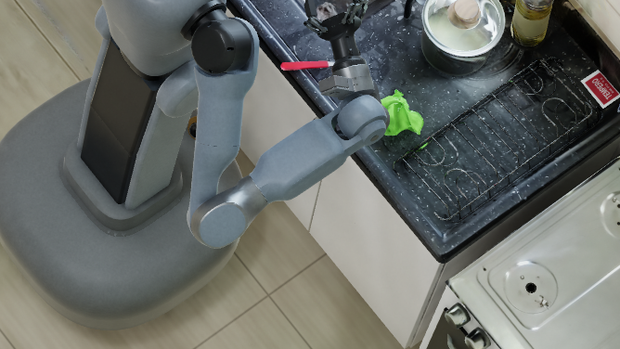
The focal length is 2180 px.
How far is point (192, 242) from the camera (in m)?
5.094
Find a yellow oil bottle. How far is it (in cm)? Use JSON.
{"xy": [523, 30], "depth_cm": 460.1}
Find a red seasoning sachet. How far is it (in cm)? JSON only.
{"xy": [592, 82], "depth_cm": 465.6}
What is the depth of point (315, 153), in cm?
427.6
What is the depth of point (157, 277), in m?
5.067
